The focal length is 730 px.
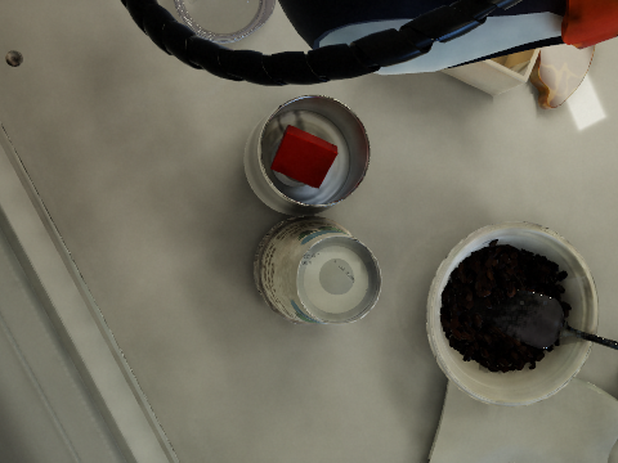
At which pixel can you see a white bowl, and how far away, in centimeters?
(505, 392), 60.4 centimeters

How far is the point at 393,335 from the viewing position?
0.643m

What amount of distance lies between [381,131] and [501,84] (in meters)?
0.111

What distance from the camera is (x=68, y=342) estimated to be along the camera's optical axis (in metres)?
0.497

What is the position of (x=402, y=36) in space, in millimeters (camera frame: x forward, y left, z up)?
(223, -29, 60)

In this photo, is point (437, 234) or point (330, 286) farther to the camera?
point (437, 234)

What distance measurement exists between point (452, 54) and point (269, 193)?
28.3cm

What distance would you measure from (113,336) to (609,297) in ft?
1.483

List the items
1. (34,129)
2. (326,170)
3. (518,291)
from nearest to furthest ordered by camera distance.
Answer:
(326,170)
(34,129)
(518,291)

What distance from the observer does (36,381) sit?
15.79 inches

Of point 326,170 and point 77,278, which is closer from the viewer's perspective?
point 326,170

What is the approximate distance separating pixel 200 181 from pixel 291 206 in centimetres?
11.6

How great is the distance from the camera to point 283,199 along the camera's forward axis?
522 mm

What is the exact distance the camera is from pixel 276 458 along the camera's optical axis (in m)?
0.627

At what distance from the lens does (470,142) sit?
65.4 centimetres

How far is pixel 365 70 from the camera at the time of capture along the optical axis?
22.9cm

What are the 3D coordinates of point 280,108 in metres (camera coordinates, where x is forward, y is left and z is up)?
(0.510, 0.020, 0.086)

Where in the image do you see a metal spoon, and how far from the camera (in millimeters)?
[546,323], 627 millimeters

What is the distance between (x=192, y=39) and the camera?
0.258 metres
